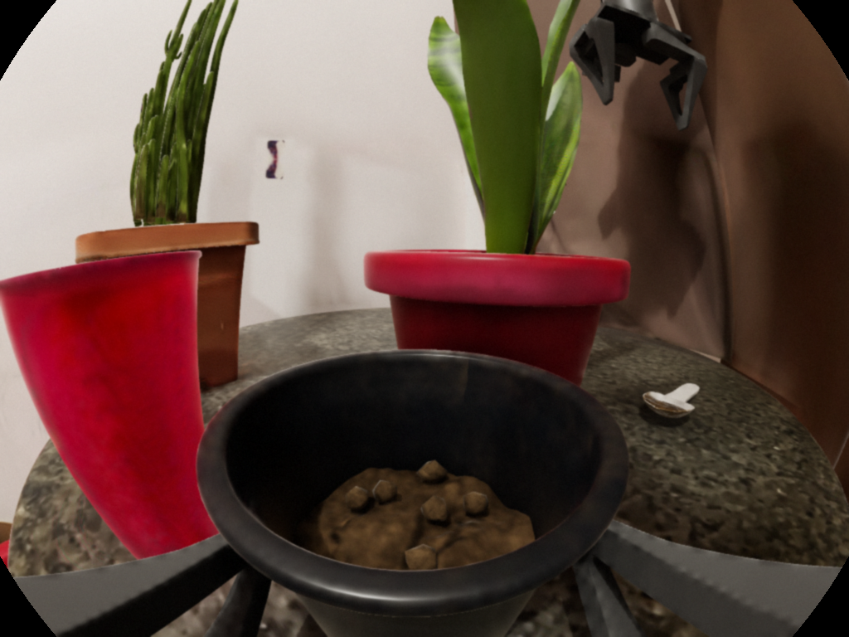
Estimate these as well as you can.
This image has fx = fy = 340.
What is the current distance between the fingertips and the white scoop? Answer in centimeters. Approximately 22.5 centimetres.
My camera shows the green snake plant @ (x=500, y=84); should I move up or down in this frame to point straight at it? Up.
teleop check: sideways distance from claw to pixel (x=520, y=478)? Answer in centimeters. 3.2 centimetres to the right.
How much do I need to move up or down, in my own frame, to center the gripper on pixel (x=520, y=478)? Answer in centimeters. 0.7 centimetres up.
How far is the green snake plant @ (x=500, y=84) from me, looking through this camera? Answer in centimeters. Approximately 12.5 centimetres.
